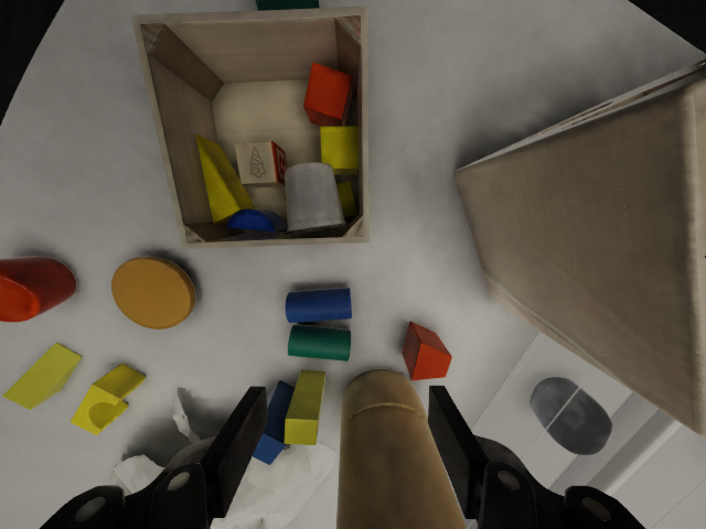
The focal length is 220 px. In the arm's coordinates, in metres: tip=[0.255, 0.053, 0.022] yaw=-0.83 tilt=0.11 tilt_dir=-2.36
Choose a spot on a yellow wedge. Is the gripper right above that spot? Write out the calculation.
Yellow wedge: pixel (218, 190)
Where the gripper would land: (349, 315)
Error right in the picture ~ -0.103 m
Error up in the picture ~ 0.110 m
Picture right, in the arm's axes = (cos(yaw), sin(yaw)) = (cos(-0.83), sin(-0.83)) = (0.675, -0.738)
Picture up, in the arm's axes = (-sin(yaw), cos(yaw)) = (0.738, 0.675)
Move = error right * picture right + error up * picture up = -0.103 * (0.675, -0.738) + 0.110 * (0.738, 0.675) = (0.012, 0.150) m
Target = tip + move = (0.255, 0.053) + (0.012, 0.150) = (0.267, 0.203) m
Length of the move = sqrt(0.012**2 + 0.150**2) = 0.150 m
Lined up (within 0.02 m)? 0.150 >= 0.02, so no
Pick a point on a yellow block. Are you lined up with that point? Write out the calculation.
Yellow block: pixel (313, 382)
Where the gripper would land: (349, 315)
Error right in the picture ~ -0.039 m
Error up in the picture ~ -0.084 m
Picture right, in the arm's axes = (cos(yaw), sin(yaw)) = (cos(-0.83), sin(-0.83)) = (0.675, -0.738)
Picture up, in the arm's axes = (-sin(yaw), cos(yaw)) = (0.738, 0.675)
Move = error right * picture right + error up * picture up = -0.039 * (0.675, -0.738) + (-0.084) * (0.738, 0.675) = (-0.088, -0.028) m
Target = tip + move = (0.255, 0.053) + (-0.088, -0.028) = (0.167, 0.025) m
Length of the move = sqrt((-0.088)**2 + (-0.028)**2) = 0.092 m
Lined up (within 0.02 m)? 0.092 >= 0.02, so no
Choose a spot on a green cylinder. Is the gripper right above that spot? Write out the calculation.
Green cylinder: pixel (340, 345)
Where the gripper would land: (349, 315)
Error right in the picture ~ -0.009 m
Error up in the picture ~ -0.032 m
Picture right, in the arm's axes = (cos(yaw), sin(yaw)) = (cos(-0.83), sin(-0.83)) = (0.675, -0.738)
Picture up, in the arm's axes = (-sin(yaw), cos(yaw)) = (0.738, 0.675)
Move = error right * picture right + error up * picture up = -0.009 * (0.675, -0.738) + (-0.032) * (0.738, 0.675) = (-0.030, -0.015) m
Target = tip + move = (0.255, 0.053) + (-0.030, -0.015) = (0.225, 0.038) m
Length of the move = sqrt((-0.030)**2 + (-0.015)**2) = 0.034 m
Lined up (within 0.02 m)? 0.034 >= 0.02, so no
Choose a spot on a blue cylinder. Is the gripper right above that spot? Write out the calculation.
Blue cylinder: pixel (296, 305)
Where the gripper would land: (349, 315)
Error right in the picture ~ -0.049 m
Error up in the picture ~ 0.010 m
Picture right, in the arm's axes = (cos(yaw), sin(yaw)) = (cos(-0.83), sin(-0.83)) = (0.675, -0.738)
Picture up, in the arm's axes = (-sin(yaw), cos(yaw)) = (0.738, 0.675)
Move = error right * picture right + error up * picture up = -0.049 * (0.675, -0.738) + 0.010 * (0.738, 0.675) = (-0.026, 0.043) m
Target = tip + move = (0.255, 0.053) + (-0.026, 0.043) = (0.229, 0.096) m
Length of the move = sqrt((-0.026)**2 + 0.043**2) = 0.050 m
Lined up (within 0.02 m)? 0.050 >= 0.02, so no
